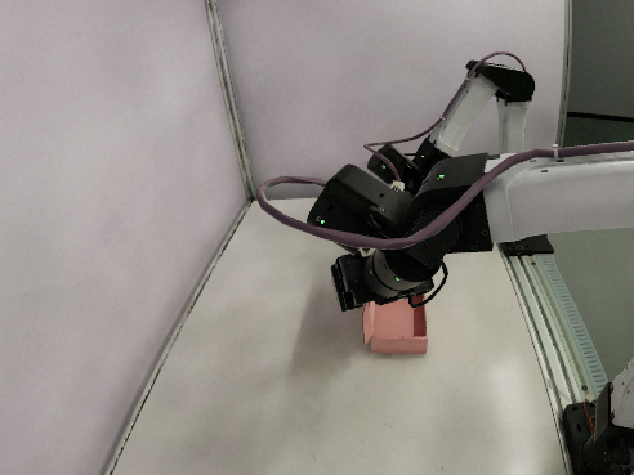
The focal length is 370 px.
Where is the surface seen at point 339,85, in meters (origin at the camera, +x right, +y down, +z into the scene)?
(0.066, -0.448, 1.033)

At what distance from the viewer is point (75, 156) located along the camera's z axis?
502 millimetres

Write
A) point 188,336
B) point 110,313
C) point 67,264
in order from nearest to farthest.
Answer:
point 67,264 < point 110,313 < point 188,336

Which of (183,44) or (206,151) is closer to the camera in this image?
(183,44)

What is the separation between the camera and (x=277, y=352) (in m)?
0.667

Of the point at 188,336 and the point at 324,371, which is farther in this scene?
the point at 188,336

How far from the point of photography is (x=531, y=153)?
0.231 meters

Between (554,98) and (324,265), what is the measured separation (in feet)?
2.865

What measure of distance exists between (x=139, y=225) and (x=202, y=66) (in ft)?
1.692

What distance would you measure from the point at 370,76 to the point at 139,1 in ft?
2.156

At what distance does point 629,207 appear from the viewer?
196 millimetres

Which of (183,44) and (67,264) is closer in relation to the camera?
(67,264)

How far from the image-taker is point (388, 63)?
0.974m

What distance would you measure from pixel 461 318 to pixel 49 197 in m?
0.742

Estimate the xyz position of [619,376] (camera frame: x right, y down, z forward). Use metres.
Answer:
(0.348, 0.159, 0.308)

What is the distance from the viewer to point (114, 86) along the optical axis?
1.910ft

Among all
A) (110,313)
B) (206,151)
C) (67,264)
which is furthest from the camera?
(206,151)

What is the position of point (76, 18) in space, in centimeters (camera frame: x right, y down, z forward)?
(-40.3, -36.8, 45.8)

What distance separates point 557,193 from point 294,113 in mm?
976

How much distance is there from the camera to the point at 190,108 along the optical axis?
2.860ft

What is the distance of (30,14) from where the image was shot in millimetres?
361

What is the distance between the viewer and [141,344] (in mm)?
659

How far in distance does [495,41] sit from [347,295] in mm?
901
